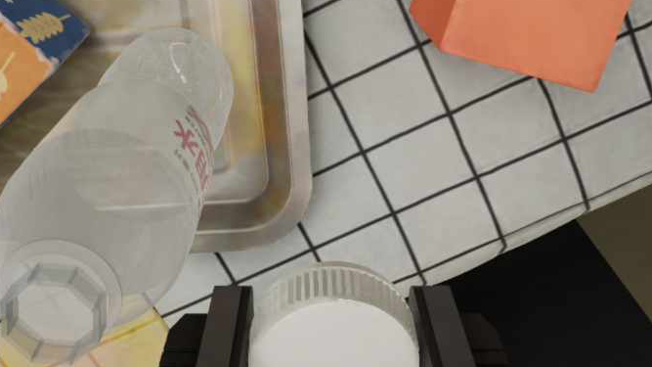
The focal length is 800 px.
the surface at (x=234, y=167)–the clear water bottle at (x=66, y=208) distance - 0.203 m
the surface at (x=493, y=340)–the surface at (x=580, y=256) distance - 0.473 m
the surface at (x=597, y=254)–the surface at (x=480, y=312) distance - 0.093 m
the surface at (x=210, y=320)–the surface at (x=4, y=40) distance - 0.226 m
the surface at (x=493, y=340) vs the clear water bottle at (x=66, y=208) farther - The clear water bottle at (x=66, y=208)
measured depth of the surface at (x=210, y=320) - 0.132 m
